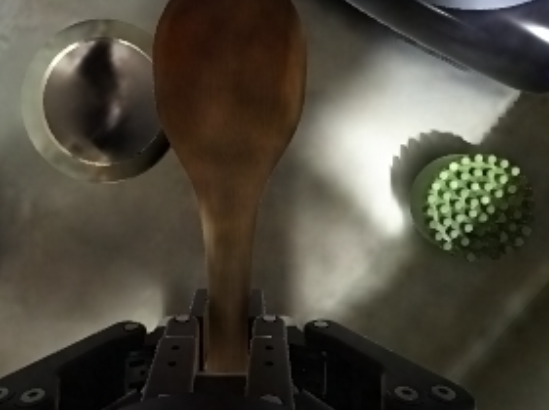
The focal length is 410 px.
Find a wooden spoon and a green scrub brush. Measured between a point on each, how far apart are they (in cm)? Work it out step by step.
Wooden spoon: pixel (254, 41), depth ≈ 18.2 cm
Green scrub brush: pixel (471, 190), depth ≈ 22.9 cm
Difference in the image plane ≈ 14.3 cm
Depth difference = 22.9 − 18.2 = 4.7 cm
Straight-line distance = √(difference in the image plane² + depth difference²) = √(14.3² + 4.7²) = 15.1 cm
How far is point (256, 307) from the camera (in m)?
0.170
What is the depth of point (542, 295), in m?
0.247
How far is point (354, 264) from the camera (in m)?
0.260
